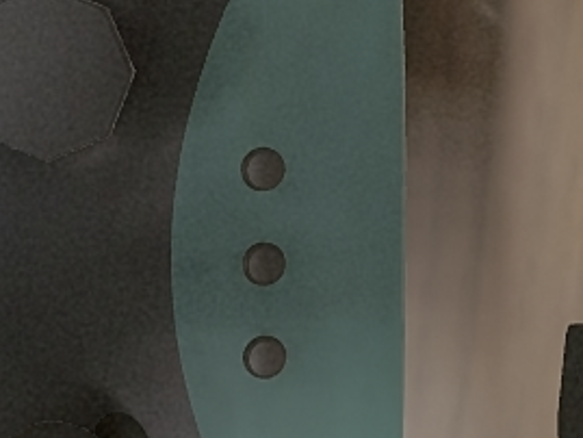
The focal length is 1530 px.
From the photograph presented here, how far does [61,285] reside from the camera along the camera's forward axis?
7.49 inches

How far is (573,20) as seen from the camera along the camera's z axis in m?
0.236

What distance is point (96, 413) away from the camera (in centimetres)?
19.2

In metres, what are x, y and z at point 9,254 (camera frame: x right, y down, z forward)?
(-0.035, 0.005, 0.190)

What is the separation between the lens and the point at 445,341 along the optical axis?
24.4 cm

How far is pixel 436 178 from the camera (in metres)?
0.239

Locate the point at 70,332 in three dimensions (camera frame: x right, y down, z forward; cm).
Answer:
(-2.8, 1.4, 19.1)

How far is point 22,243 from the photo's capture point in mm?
189

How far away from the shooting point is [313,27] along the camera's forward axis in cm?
18.9

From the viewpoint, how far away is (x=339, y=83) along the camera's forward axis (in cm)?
19.1

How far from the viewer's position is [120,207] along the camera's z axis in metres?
0.189
